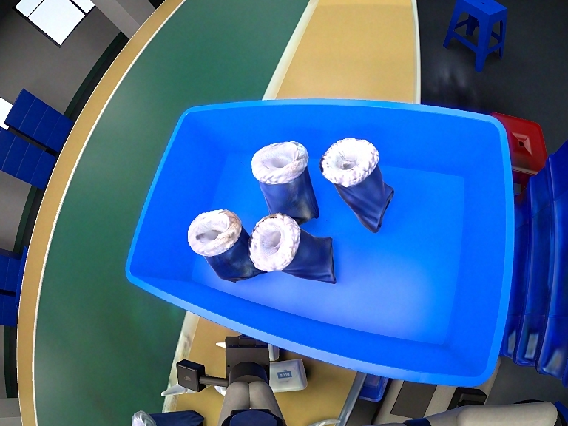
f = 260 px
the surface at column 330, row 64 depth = 645 millimetres.
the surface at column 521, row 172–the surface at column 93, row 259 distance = 1589 millimetres.
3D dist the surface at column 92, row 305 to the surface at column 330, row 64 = 1096 millimetres.
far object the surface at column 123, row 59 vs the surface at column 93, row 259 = The surface at column 123, row 59.
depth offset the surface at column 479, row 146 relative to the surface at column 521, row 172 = -323 millimetres.
